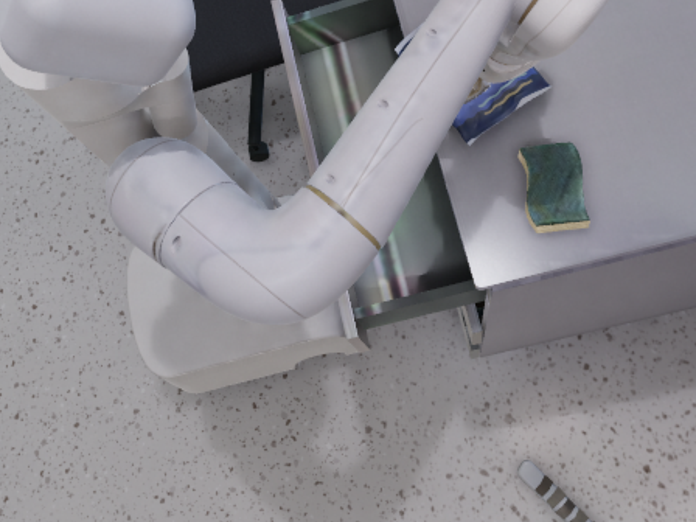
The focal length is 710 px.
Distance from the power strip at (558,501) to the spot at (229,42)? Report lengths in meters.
approximately 1.25 m
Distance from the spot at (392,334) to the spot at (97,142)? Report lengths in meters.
approximately 1.13 m
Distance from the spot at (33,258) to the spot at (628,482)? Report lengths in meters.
approximately 1.67 m
